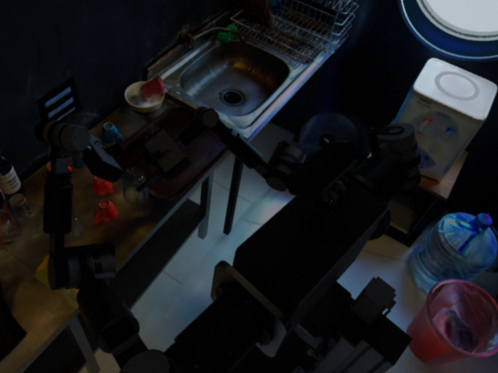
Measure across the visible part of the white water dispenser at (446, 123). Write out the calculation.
True span ≈ 31.0 cm
Edge pixels: (404, 101), (473, 137)
Span in pixels = √((473 − 404)² + (137 − 101)²) = 78 px
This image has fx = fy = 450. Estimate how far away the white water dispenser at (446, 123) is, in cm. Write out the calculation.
Depth = focal length × true span ÷ span in pixels = 450 × 31.0 ÷ 78 = 178.8 cm
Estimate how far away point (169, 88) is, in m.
1.842
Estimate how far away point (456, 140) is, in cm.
188.9
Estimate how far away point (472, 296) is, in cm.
193.1
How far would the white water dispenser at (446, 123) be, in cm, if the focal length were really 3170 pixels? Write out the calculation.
Depth = focal length × true span ÷ span in pixels = 3170 × 31.0 ÷ 78 = 1259.9 cm
